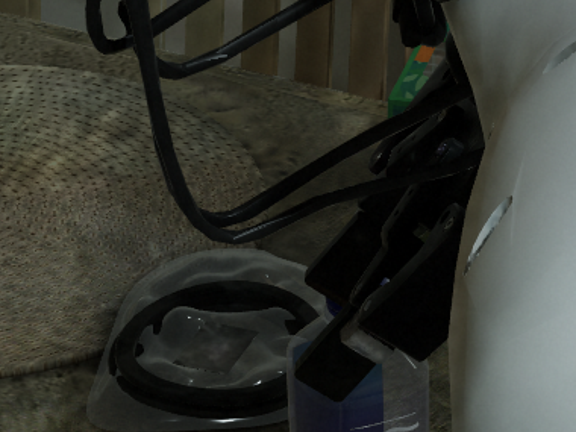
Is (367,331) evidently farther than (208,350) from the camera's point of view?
No

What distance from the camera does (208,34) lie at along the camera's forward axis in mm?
1844

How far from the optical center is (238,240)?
2.370 feet

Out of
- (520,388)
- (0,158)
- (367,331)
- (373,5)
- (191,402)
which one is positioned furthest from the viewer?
(373,5)

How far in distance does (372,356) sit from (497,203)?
429 millimetres

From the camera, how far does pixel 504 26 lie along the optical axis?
20.26 inches

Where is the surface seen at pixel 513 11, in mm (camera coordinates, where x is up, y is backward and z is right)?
(43, -512, 47)

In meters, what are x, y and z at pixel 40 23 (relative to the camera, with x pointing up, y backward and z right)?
(0.140, -1.771, -0.181)

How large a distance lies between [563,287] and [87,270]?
3.575 ft

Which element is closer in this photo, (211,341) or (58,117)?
(211,341)

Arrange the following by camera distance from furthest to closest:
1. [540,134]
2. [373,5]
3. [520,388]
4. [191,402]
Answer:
[373,5] → [191,402] → [540,134] → [520,388]

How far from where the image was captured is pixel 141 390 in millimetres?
1343

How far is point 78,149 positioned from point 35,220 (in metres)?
0.09

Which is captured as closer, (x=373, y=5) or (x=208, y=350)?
(x=208, y=350)

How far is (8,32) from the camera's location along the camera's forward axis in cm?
175.8

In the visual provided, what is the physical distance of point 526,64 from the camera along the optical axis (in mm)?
494

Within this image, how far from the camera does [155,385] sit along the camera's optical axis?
1.34 m

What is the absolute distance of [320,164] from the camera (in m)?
0.73

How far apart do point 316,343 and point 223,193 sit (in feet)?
2.23

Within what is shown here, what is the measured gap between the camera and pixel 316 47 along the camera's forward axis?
1.82 meters

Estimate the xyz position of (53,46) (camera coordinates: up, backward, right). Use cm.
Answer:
(12.2, -173.9, -16.8)

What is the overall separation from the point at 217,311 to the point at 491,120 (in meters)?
0.91

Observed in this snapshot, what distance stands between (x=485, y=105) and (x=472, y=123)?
33.9 centimetres
